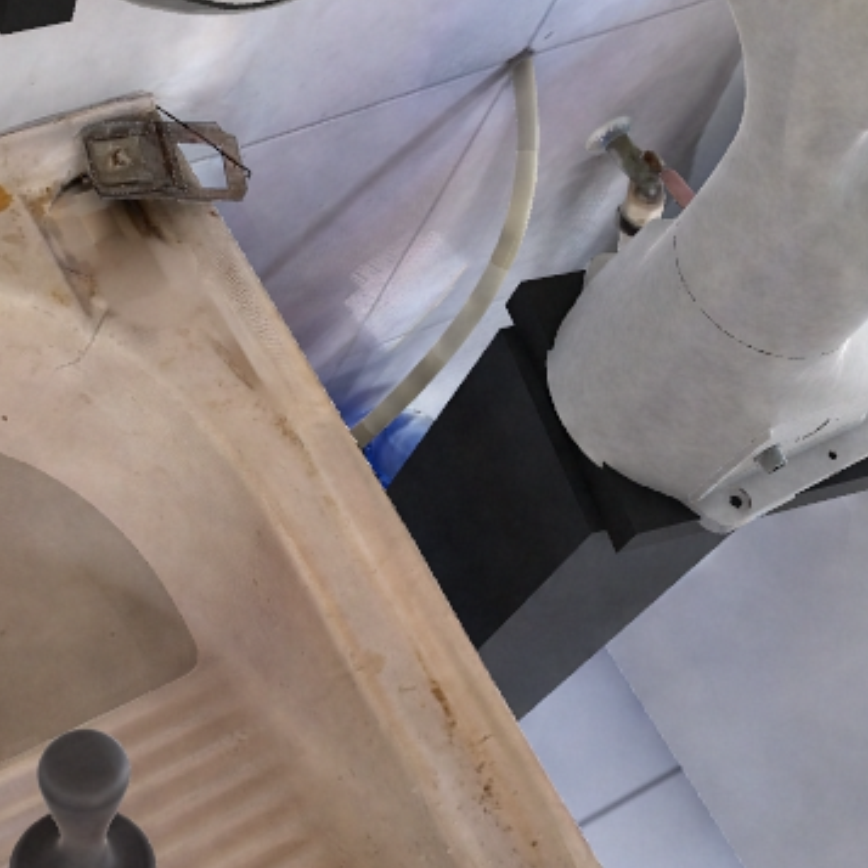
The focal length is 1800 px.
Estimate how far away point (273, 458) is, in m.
1.017
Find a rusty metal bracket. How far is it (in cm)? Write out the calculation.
Position in the image: (127, 168)
Edges: (85, 153), (240, 153)
Apparent span = 240 - 85 = 155 px
Actual span ≈ 9.7 cm
Depth = focal length * actual span / apparent span = 1800 * 9.7 / 155 = 112.6 cm
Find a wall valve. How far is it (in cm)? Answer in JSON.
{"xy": [630, 215], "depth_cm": 157.2}
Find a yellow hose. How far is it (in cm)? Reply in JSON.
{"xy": [363, 436], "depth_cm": 141.1}
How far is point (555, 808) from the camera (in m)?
0.942
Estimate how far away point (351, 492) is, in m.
1.014
